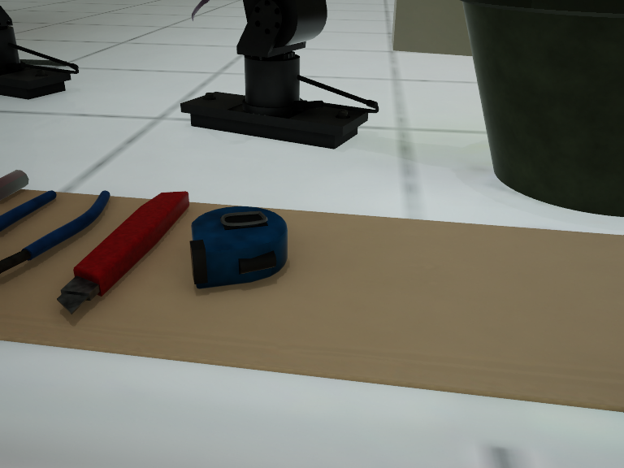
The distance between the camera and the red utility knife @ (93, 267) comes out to 35.3 cm.
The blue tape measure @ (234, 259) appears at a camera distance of 35.8 cm.
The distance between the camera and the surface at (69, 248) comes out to 41.0 cm.
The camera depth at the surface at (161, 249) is 41.1 cm.
